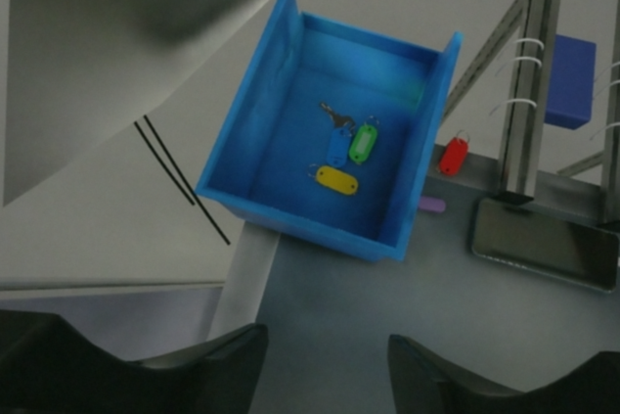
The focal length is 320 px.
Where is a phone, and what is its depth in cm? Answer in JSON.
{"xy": [518, 229], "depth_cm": 34.4}
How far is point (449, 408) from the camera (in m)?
0.080
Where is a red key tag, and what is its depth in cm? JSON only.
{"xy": [459, 153], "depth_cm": 36.5}
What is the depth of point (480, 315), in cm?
33.3
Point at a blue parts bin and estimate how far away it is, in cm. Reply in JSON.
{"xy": [273, 127], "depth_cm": 36.4}
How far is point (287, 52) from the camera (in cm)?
32.7
